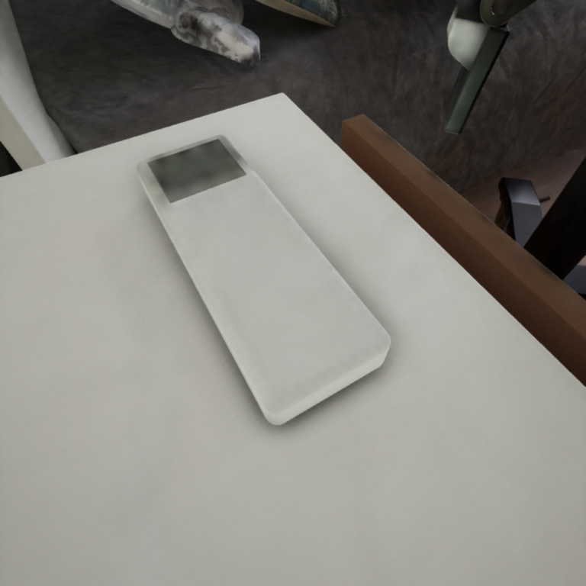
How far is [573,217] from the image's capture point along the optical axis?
592 millimetres

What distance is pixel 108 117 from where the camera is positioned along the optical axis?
18.80 inches

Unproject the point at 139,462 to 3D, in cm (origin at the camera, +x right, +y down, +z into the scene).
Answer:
(-4.3, 4.8, 10.6)

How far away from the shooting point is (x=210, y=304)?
0.116 meters

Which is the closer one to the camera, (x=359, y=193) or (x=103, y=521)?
(x=103, y=521)

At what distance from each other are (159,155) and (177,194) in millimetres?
28

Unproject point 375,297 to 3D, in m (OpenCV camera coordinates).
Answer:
(0.030, 0.002, 0.136)

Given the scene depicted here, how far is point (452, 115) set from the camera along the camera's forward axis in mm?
153

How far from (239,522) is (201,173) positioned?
0.395 ft

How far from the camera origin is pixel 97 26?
0.639 metres

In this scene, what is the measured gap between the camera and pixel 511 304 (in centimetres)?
17.2

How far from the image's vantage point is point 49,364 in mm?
124

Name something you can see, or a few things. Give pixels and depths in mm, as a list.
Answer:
- white remote control (226, 241): 128 mm

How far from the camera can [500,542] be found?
9.3 cm

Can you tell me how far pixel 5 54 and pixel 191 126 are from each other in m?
0.383

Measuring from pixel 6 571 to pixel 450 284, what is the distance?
0.505 ft

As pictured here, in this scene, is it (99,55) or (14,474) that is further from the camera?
(99,55)

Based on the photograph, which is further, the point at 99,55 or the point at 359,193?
the point at 99,55
